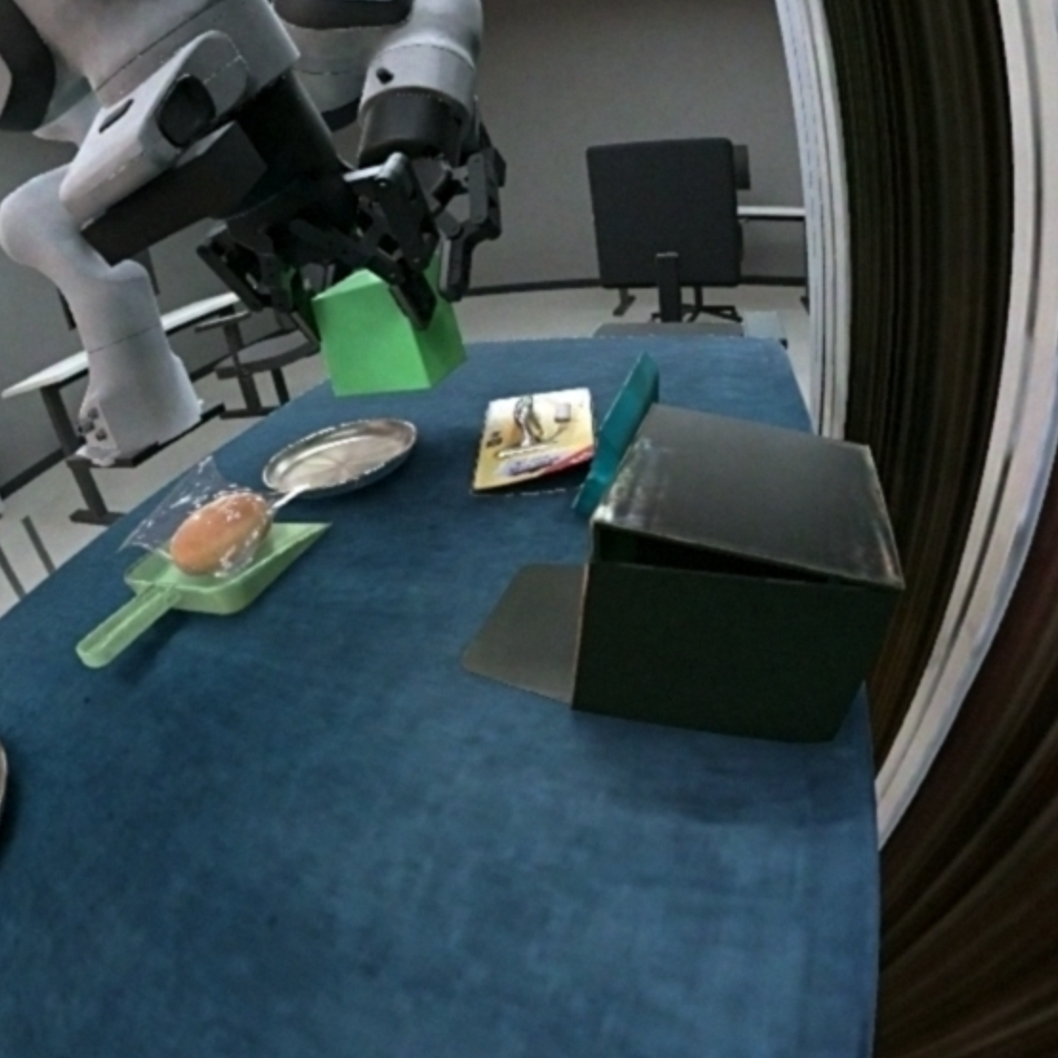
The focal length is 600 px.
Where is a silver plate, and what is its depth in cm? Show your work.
Pixel: (333, 470)
Endpoints: (263, 485), (418, 433)
Span in the image = √((418 - 263)² + (485 - 433)²) = 163 px
Real span ≈ 13.6 cm
Depth = focal length × real span / span in the image = 600 × 13.6 / 163 = 50.1 cm
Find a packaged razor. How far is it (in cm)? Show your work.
Pixel: (550, 430)
Endpoints: (479, 446), (591, 430)
Span in the image = √((591 - 479)² + (446 - 430)²) = 113 px
Real span ≈ 9.2 cm
Depth = focal length × real span / span in the image = 600 × 9.2 / 113 = 48.8 cm
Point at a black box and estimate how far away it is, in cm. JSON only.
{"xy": [701, 508], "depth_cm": 19.2}
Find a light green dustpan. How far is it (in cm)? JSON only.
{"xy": [239, 592], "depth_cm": 32.7}
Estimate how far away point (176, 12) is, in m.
0.14
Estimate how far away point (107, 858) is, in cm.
18.7
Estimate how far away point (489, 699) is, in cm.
25.3
